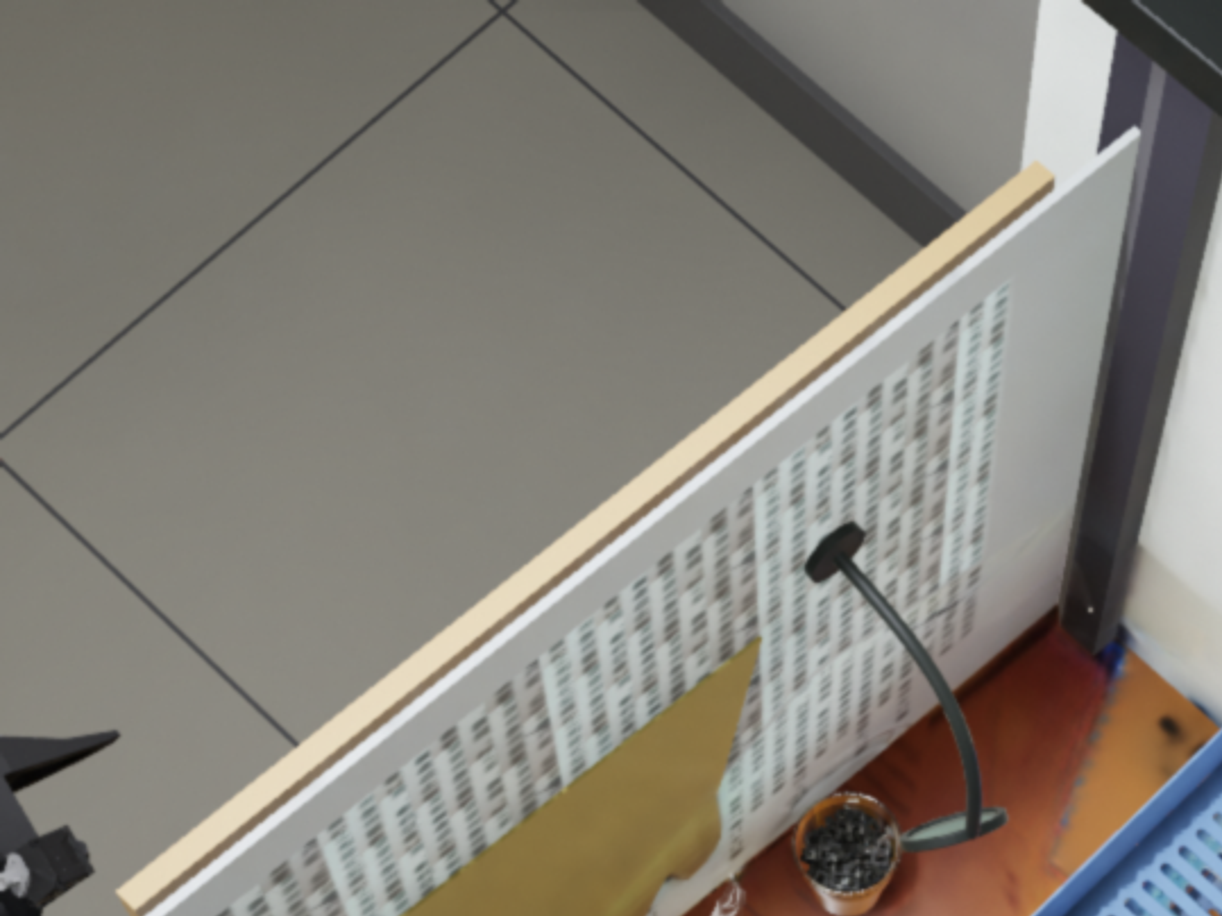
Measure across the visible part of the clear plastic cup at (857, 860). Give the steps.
Real size ≈ 6.5 cm
Endpoints: (818, 798), (879, 895)
Apparent size = √((879 − 818)² + (895 − 798)²) = 115 px
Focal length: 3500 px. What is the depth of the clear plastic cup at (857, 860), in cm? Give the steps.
Distance = focal length × real size ÷ apparent size = 3500 × 6.5 ÷ 115 = 197.8 cm
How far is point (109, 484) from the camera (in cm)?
293.0
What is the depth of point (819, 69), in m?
2.943
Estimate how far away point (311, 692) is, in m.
2.871
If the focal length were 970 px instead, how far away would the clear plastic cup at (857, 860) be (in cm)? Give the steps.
Distance = focal length × real size ÷ apparent size = 970 × 6.5 ÷ 115 = 54.8 cm
